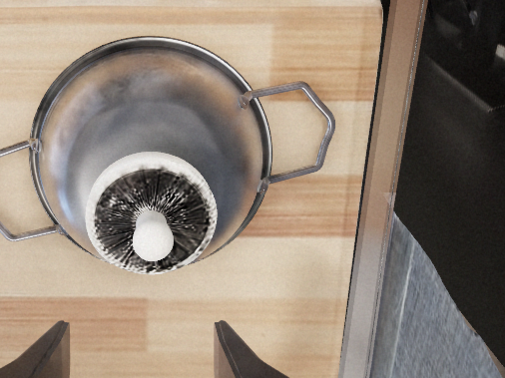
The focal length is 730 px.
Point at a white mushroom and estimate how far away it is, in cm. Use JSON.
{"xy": [177, 219], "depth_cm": 24.7}
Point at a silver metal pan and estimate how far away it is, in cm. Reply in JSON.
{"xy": [99, 127], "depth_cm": 26.0}
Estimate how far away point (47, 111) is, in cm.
28.3
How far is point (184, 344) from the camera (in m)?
0.334
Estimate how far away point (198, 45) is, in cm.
27.4
